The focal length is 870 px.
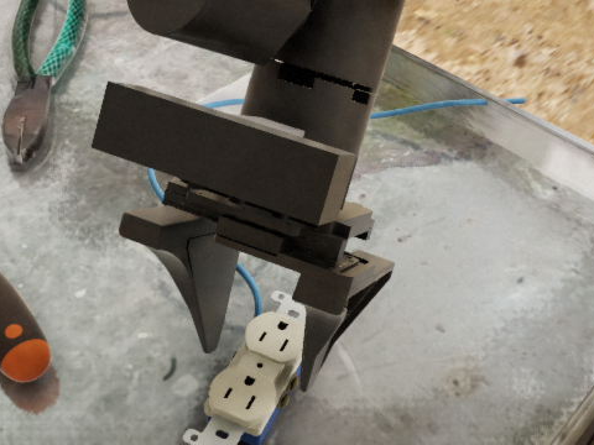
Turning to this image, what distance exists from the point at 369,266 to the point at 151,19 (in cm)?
13.7

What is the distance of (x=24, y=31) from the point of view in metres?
0.664

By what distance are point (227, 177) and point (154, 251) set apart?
0.354 ft

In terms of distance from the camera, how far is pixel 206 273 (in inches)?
16.68

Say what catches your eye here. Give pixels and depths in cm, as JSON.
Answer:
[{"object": "blue wire", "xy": [375, 114], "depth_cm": 62.0}, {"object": "green handled pliers", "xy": [17, 132], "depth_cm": 58.0}]

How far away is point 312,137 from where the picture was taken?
367mm

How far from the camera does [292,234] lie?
1.138ft

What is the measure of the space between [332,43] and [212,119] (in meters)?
0.082

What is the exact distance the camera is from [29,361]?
17.64 inches

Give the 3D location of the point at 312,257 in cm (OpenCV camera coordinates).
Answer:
(0.7, 1.5, 36.7)

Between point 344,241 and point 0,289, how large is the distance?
21.8 centimetres

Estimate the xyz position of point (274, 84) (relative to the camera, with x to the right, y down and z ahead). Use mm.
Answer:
(-10, -59, 368)

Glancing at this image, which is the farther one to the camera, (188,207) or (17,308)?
(17,308)

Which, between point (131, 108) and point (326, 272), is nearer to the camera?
point (131, 108)

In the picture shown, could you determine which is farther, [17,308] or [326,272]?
[17,308]

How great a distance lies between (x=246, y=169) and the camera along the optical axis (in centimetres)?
30.0

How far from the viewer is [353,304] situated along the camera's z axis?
0.419 meters

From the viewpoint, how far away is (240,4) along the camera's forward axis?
312mm
